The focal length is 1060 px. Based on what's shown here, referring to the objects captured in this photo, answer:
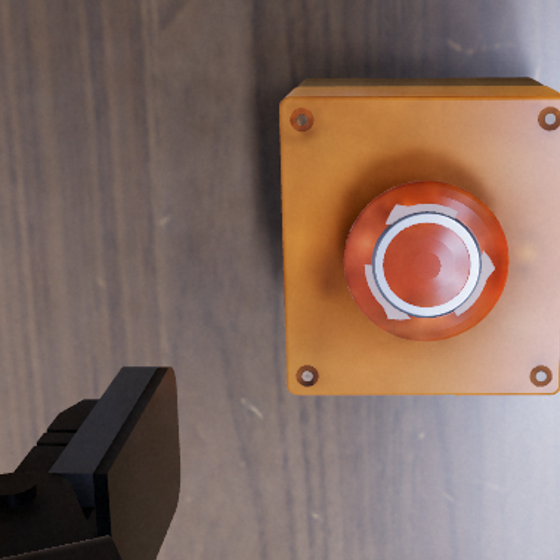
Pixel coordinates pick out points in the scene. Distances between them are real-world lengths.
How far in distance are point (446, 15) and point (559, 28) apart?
0.109 ft

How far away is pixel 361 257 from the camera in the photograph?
0.25 m

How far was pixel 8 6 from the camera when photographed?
31.9cm

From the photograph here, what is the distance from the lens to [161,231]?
1.088 ft

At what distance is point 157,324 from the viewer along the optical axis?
34.0 cm

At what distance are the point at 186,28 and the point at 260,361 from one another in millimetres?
105

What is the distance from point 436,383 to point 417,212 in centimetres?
5.0

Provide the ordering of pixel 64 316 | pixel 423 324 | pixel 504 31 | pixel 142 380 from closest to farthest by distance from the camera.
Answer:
pixel 142 380 → pixel 423 324 → pixel 504 31 → pixel 64 316

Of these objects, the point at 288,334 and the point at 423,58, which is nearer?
the point at 288,334

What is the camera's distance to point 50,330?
1.128 ft

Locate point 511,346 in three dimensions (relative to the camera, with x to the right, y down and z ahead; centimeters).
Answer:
(5.9, 1.7, 26.4)

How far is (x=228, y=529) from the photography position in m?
0.36

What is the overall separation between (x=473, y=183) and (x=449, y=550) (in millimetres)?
149

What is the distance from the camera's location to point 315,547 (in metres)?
0.35

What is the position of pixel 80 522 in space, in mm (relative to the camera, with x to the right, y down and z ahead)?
(-19, 24, 106)

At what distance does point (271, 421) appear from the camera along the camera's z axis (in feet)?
1.13

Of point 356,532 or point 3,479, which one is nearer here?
point 3,479
